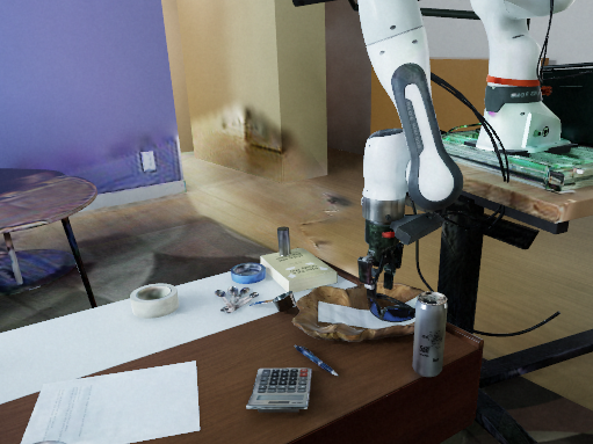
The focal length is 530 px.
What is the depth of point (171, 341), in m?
1.13
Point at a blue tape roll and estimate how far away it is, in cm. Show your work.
Position in the image: (237, 270)
Edges: (231, 273), (265, 273)
Size in the image = 265 − 231 = 34 px
Actual size ≈ 9.1 cm
Depth = focal length × actual size / size in the image = 530 × 9.1 / 34 = 141.9 cm
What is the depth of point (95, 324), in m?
1.21
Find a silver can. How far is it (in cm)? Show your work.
Position in the image: (424, 335)
Edges: (427, 376), (432, 292)
Size in the image = √((432 − 427)² + (376 − 292)²) = 84 px
Actual size ≈ 15.9 cm
Depth = focal length × actual size / size in the image = 530 × 15.9 / 84 = 100.3 cm
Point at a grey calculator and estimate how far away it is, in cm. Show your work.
Position in the image: (274, 399)
Edges: (252, 390), (309, 390)
Size in the image = 309 − 252 = 57 px
Actual size ≈ 10.1 cm
Depth = focal length × actual size / size in the image = 530 × 10.1 / 57 = 93.9 cm
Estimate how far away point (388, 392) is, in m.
0.95
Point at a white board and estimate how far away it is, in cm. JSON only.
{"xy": [56, 348], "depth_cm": 111.5}
